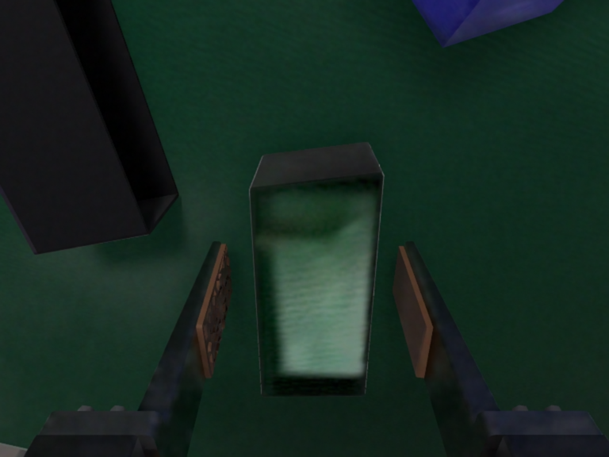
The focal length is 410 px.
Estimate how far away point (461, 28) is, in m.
0.138
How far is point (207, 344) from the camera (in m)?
0.137
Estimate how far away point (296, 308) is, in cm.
15.7
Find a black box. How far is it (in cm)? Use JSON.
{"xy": [322, 305], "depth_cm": 15.7}
